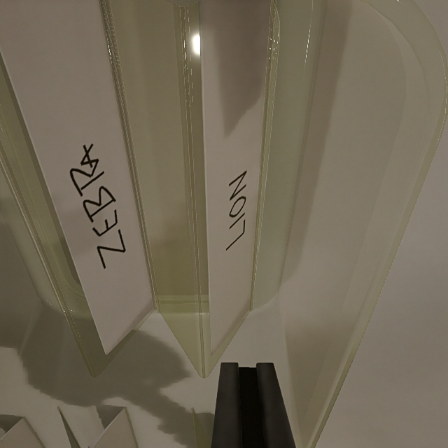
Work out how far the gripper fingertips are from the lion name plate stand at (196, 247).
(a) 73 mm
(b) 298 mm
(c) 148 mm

a

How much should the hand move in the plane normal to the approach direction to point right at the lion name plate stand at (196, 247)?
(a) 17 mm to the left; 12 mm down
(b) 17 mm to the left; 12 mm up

b

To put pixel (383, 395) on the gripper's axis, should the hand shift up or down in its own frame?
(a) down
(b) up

a

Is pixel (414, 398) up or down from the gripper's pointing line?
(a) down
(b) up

a

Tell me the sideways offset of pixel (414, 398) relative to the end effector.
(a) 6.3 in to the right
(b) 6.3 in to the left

a

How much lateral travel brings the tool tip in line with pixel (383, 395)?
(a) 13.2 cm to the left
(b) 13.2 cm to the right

b

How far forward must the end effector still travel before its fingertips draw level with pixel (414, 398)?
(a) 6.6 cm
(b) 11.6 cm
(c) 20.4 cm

c

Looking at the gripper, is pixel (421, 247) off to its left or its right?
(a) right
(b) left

a

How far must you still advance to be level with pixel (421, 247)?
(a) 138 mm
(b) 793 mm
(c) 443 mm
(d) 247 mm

a

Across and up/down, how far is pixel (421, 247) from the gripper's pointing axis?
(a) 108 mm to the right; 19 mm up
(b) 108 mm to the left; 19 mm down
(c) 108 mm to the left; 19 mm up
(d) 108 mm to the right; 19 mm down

d

